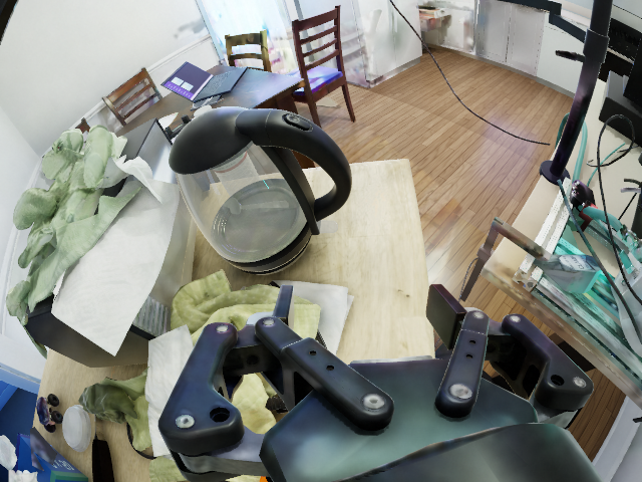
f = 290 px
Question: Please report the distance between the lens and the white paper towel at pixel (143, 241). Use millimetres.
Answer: The white paper towel at pixel (143, 241) has a depth from the camera of 269 millimetres.

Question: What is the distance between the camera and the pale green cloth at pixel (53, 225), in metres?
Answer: From where the picture was taken, the pale green cloth at pixel (53, 225) is about 0.243 metres away.

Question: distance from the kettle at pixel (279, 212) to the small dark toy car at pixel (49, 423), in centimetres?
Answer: The distance from the kettle at pixel (279, 212) to the small dark toy car at pixel (49, 423) is 61.3 centimetres.

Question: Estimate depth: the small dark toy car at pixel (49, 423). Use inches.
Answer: From the viewpoint of this photo, the small dark toy car at pixel (49, 423) is 11.7 inches away.

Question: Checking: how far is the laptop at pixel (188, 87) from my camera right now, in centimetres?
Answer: In this image, the depth of the laptop at pixel (188, 87) is roughly 130.1 centimetres.

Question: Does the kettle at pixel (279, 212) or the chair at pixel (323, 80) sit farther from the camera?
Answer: As for the kettle at pixel (279, 212) and the chair at pixel (323, 80), the farther away is the chair.

